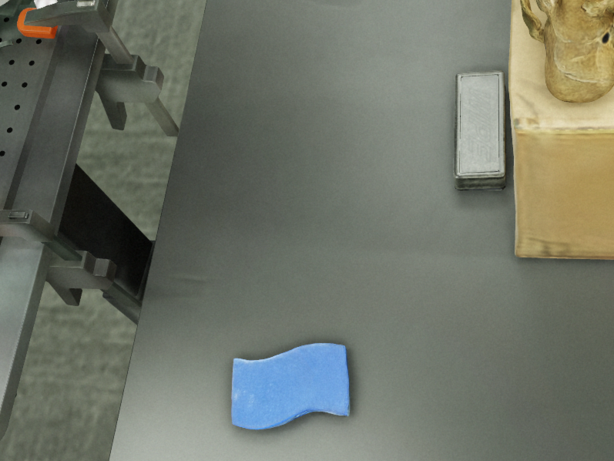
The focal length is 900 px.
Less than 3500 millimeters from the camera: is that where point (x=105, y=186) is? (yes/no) yes
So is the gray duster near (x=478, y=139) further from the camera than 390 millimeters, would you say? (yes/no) yes
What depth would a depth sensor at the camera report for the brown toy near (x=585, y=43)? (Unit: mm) 611 millimeters
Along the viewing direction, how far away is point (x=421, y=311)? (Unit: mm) 883 millimeters
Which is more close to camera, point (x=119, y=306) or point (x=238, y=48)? point (x=238, y=48)
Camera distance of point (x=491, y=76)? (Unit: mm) 935 millimeters
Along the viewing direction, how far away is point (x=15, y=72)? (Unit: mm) 913 millimeters
